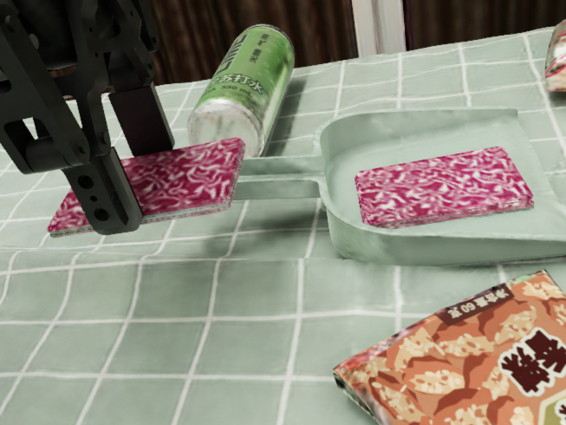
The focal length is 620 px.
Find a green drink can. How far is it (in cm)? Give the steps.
Position in the image: (251, 68)
Edges: (212, 78), (280, 104)
Size in pixels = sqrt((280 - 212)**2 + (104 - 78)**2) = 73 px
Actual size ~ 5.4 cm
Depth = focal length * actual size / size in pixels = 620 * 5.4 / 73 = 45.9 cm
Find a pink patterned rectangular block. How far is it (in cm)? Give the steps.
Position in the image: (387, 206)
Edges: (358, 202), (520, 175)
Size in pixels = sqrt((520 - 358)**2 + (202 - 175)**2) = 164 px
Actual size ~ 8.9 cm
Depth = focal length * actual size / size in pixels = 620 * 8.9 / 164 = 33.6 cm
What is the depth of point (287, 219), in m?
0.37
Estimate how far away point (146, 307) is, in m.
0.34
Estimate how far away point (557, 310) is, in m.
0.23
